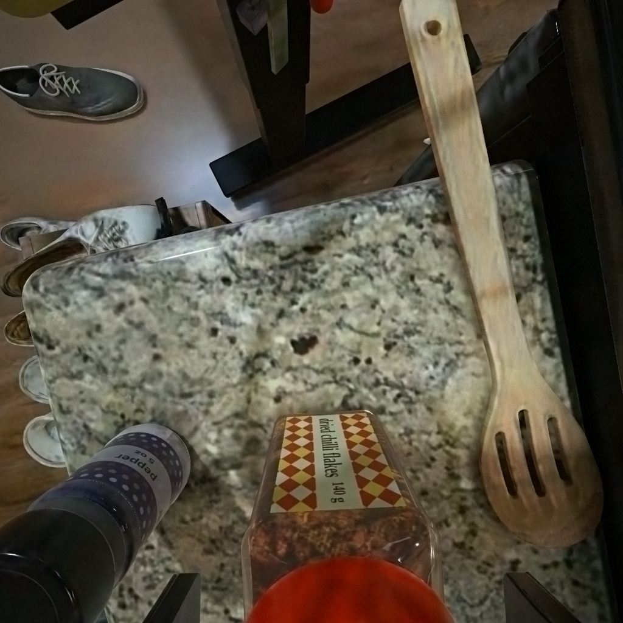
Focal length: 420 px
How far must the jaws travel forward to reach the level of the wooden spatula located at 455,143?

5.8 centimetres

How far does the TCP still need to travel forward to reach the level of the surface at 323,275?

7.8 centimetres

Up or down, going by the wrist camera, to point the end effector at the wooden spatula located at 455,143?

up

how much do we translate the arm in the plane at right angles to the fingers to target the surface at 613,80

right 10.6 centimetres, up 17.8 centimetres

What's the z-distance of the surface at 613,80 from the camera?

16.2 centimetres

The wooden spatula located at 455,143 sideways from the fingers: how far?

right 6.2 centimetres

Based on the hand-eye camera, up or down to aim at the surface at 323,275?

up

